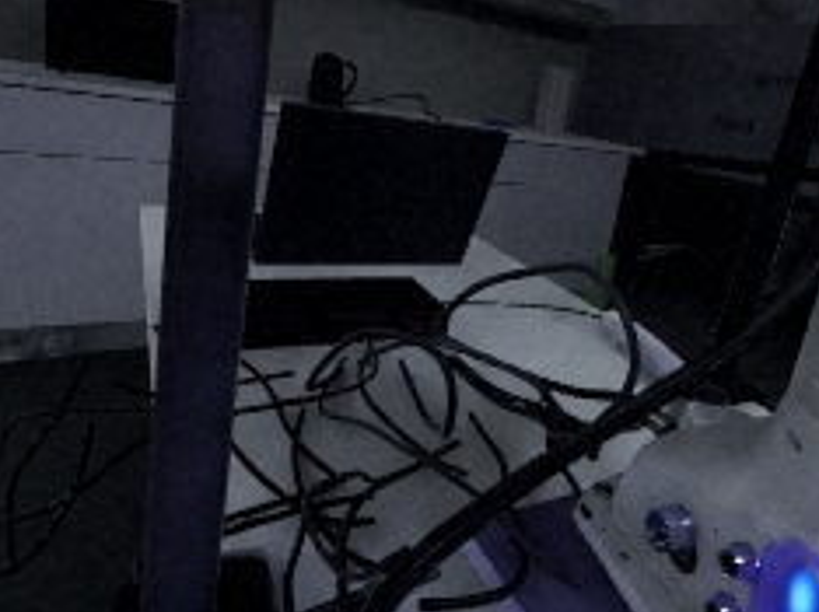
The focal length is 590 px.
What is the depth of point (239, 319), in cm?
25.9
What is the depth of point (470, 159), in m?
0.89
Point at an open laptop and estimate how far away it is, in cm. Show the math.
Location: (425, 180)
Endpoints: (266, 181), (482, 211)
Apparent size = sqrt((482 - 266)**2 + (211 - 181)**2) = 218 px
Physical size ~ 33.9 cm
Distance from the camera = focal length * physical size / apparent size = 590 * 33.9 / 218 = 91.7 cm
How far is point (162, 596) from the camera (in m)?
0.28
